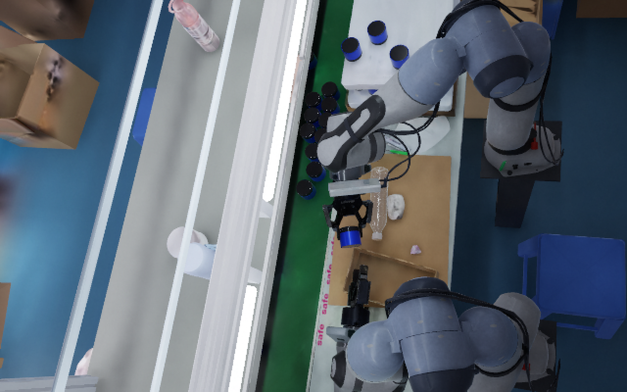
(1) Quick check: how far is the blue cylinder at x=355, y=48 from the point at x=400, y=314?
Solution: 0.96 metres.
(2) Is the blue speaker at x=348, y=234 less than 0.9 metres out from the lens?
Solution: Nope.
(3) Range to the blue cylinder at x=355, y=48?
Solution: 1.60 metres.
